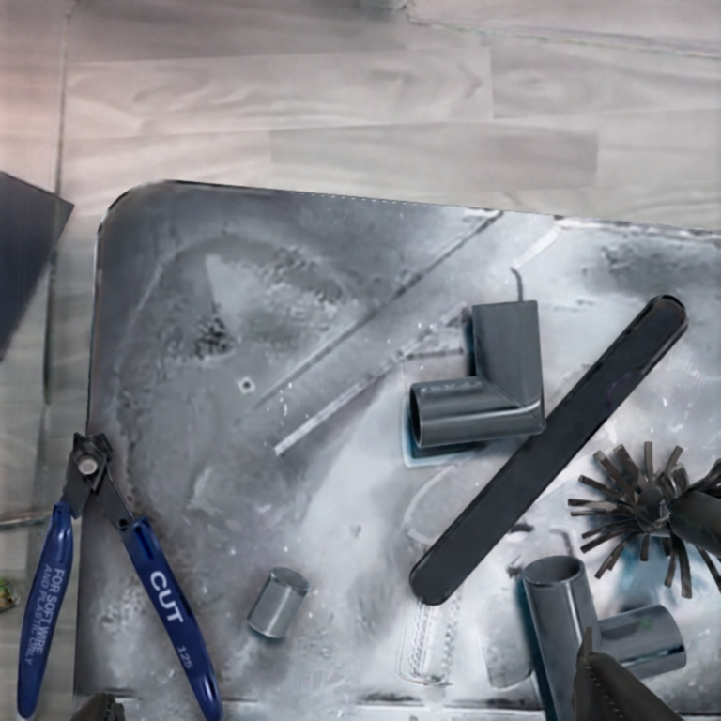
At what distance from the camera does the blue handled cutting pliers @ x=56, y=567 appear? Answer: ~0.274 m.
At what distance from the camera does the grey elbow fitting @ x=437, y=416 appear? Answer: ~0.265 m.
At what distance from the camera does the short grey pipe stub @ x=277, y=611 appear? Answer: ~0.274 m.
